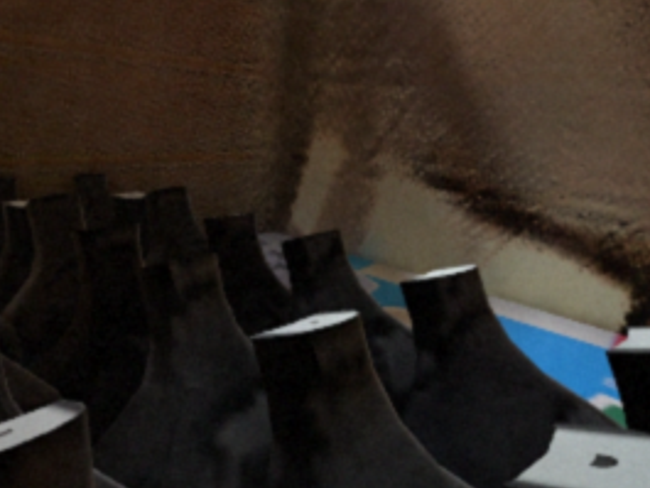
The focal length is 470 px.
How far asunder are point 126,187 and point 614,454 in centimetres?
25.1

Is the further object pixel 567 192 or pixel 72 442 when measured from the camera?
pixel 567 192

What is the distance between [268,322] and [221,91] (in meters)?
0.200

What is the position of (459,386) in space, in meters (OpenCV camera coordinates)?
(0.025, 0.028, 0.099)

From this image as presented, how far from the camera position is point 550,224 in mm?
241

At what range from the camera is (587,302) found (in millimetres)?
237

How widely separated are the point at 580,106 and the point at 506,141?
0.034m

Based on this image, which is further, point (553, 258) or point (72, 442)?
point (553, 258)

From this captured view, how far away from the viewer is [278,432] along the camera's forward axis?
7.2 centimetres

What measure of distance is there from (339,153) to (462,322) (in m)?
0.223

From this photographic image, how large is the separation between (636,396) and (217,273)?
7.5 centimetres

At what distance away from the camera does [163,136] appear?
0.864 ft

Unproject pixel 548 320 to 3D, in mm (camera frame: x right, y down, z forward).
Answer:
(102, 34, 239)

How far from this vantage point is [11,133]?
7.92 inches

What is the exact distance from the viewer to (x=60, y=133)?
21.8 centimetres

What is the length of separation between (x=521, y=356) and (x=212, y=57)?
249 millimetres

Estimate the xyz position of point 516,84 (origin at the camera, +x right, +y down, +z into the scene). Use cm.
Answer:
(9.2, -8.0, 24.0)

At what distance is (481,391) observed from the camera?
97 millimetres

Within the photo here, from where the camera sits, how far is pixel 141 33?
23.7 centimetres

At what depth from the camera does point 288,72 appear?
326 millimetres
